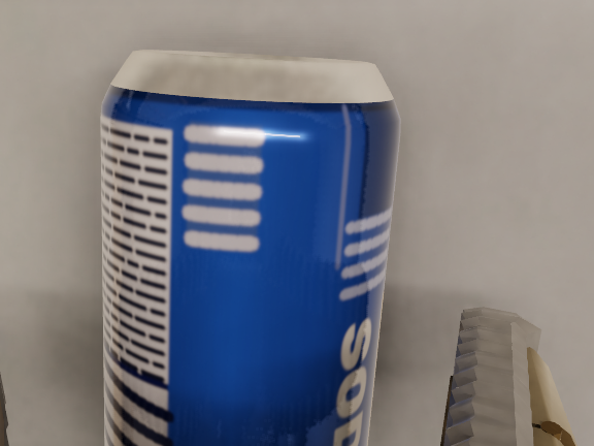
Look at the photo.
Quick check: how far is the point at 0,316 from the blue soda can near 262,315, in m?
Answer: 0.106 m
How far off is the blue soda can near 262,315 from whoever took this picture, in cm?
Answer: 12.5 cm
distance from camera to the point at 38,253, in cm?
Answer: 18.8 cm
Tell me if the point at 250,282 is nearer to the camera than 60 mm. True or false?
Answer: false
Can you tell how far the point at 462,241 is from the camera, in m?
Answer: 0.193 m
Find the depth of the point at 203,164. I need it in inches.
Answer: 4.6 in
